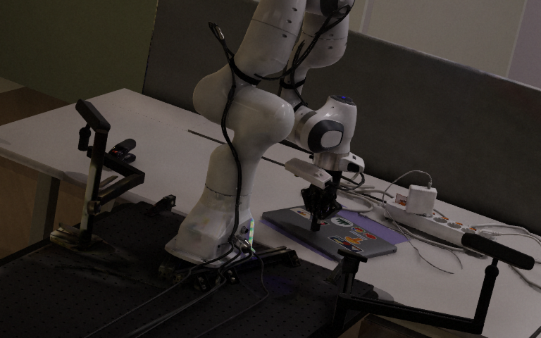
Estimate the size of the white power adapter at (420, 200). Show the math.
Physical size ~ 7.6 cm
Opposite edges: (418, 214), (423, 186)
Size in pixels = sqrt((423 - 418)**2 + (214 - 186)**2) = 28 px
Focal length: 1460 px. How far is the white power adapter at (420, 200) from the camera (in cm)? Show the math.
Distance = focal length * physical size / size in pixels = 1460 * 7.6 / 28 = 396.3 cm
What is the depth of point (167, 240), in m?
3.463
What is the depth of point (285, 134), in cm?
323.5
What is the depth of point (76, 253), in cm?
330.0
